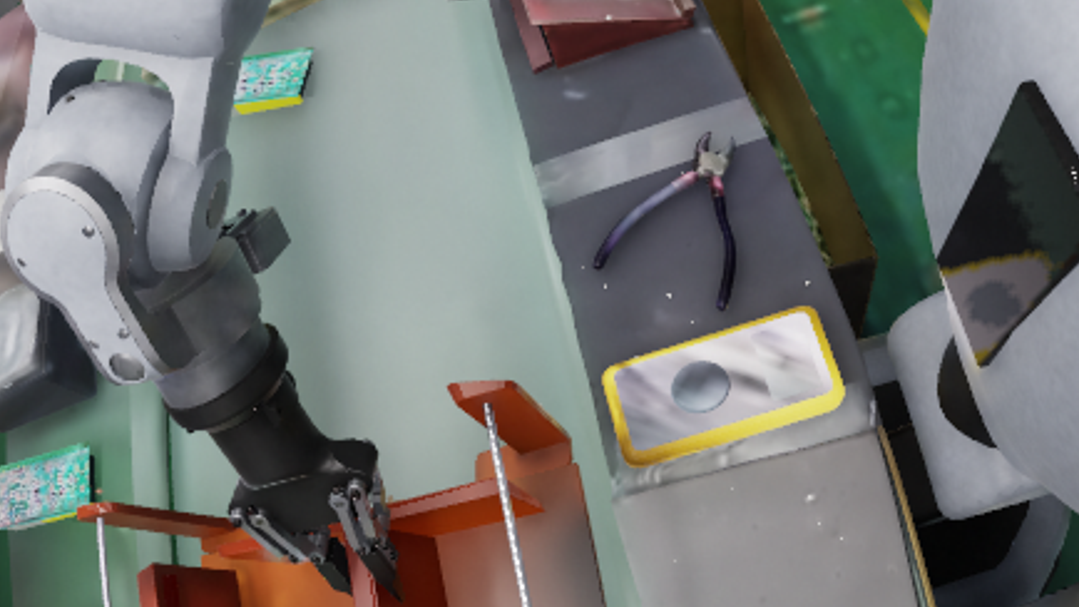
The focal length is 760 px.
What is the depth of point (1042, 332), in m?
0.243
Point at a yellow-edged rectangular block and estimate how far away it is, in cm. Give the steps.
Location: (739, 364)
Opposite edges: (614, 421), (832, 353)
Size in pixels = sqrt((832 - 614)^2 + (421 - 353)^2) = 228 px
Real size ≈ 17.2 cm
Distance = focal length * real size / size in pixels = 760 * 17.2 / 228 = 57.3 cm
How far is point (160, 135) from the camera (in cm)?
26.1
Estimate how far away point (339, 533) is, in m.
0.477
